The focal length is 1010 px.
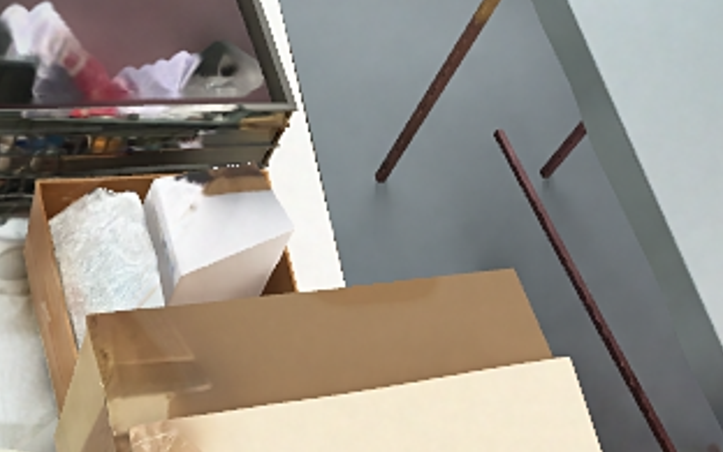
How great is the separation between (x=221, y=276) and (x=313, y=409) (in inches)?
11.58

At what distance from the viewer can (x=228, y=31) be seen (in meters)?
1.349

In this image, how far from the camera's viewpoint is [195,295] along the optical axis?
1157 mm

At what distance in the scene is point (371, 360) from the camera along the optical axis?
990 millimetres

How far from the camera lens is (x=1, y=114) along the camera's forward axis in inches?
44.37

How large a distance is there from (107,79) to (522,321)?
574 mm

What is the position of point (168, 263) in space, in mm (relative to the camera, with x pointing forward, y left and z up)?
(1118, 218, -42)

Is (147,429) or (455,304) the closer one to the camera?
(147,429)

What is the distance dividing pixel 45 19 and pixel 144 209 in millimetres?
290

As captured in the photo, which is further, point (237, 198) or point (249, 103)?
point (249, 103)

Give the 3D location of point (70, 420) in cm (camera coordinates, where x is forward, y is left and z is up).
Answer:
(104.3, 31.0, -20.7)

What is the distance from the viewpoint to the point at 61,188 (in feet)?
3.855

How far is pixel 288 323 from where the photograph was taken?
0.977 meters

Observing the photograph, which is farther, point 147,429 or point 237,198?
point 237,198

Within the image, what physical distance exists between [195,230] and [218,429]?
0.317 metres

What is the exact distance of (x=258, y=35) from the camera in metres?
1.366

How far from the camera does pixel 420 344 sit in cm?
102.2
